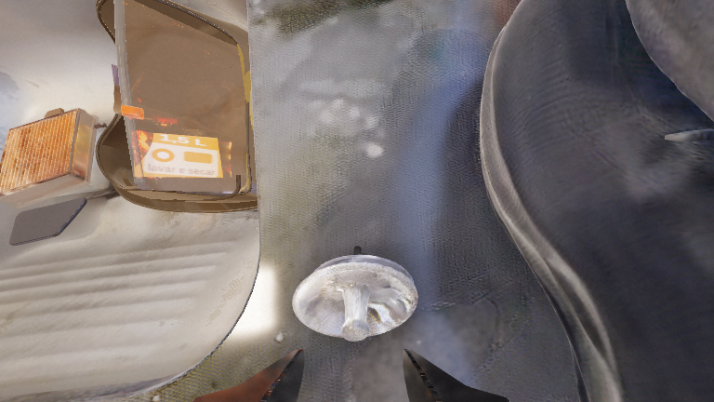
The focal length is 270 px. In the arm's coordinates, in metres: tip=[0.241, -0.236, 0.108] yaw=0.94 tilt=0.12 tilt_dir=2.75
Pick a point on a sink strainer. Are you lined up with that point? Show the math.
Sink strainer: at (346, 288)
Where the gripper would land: (356, 327)
Error right in the image ≈ -0.005 m
Error up in the image ≈ 0.014 m
Image right, in the arm's axes = (cos(yaw), sin(yaw)) = (cos(0.94), sin(0.94)) = (0.590, 0.808)
Image up, in the arm's axes = (-sin(yaw), cos(yaw)) = (-0.808, 0.590)
Move = error right × image right + error up × image up = -0.005 × (0.590, 0.808) + 0.014 × (-0.808, 0.590) = (-0.014, 0.004) m
Target = tip + move = (0.241, -0.236) + (-0.014, 0.004) = (0.227, -0.232) m
Distance to move = √((-0.014)² + 0.004²) = 0.015 m
Lined up (within 0.02 m)? 0.015 < 0.02, so yes
